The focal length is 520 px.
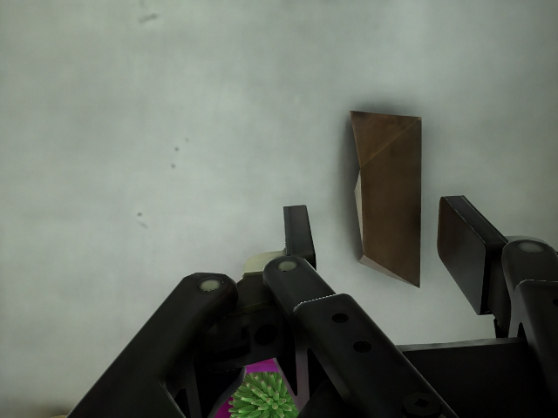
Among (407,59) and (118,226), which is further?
(118,226)

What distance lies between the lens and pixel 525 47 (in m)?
0.18

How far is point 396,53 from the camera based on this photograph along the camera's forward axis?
7.14 inches

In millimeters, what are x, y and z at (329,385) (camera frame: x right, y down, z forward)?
(9, 32, 94)

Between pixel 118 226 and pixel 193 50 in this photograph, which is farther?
pixel 118 226

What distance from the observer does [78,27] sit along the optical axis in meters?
0.18

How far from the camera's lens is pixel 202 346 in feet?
0.39

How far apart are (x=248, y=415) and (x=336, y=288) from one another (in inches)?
2.43

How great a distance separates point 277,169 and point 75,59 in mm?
81

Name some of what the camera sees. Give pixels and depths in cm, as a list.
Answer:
- brown angular block (398, 252): 18.7 cm

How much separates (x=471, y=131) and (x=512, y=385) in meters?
0.13

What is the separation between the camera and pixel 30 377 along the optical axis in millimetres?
234

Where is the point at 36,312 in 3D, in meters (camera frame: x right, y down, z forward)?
(-0.103, 0.044, 0.220)

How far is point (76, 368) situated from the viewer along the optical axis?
0.762ft

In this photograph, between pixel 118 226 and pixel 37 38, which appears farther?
pixel 118 226

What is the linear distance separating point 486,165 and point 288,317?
126 mm

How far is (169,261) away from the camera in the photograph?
0.695 ft

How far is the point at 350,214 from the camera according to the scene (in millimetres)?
205
